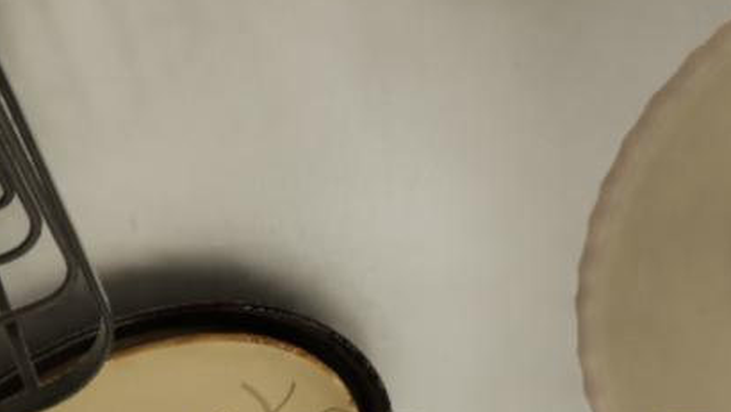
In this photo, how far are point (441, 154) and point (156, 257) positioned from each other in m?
0.139

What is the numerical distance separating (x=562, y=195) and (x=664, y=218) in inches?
11.95

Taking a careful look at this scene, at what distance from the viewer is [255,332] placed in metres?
0.426

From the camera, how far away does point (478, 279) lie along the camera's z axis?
483 millimetres

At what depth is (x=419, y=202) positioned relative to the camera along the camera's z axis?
441 mm

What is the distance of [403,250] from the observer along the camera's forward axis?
45.3cm

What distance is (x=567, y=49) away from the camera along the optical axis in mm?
427

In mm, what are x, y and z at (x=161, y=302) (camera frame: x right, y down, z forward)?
(-88, 42, 416)

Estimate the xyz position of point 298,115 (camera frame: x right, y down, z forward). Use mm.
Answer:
(-27, -41, 392)

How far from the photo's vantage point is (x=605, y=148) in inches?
18.54

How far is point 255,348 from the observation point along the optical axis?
1.356 ft

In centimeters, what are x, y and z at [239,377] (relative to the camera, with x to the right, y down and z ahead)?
(-5.5, 8.0, 42.8)

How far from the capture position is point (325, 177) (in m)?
0.413

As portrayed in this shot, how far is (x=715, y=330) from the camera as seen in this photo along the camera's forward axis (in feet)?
0.572
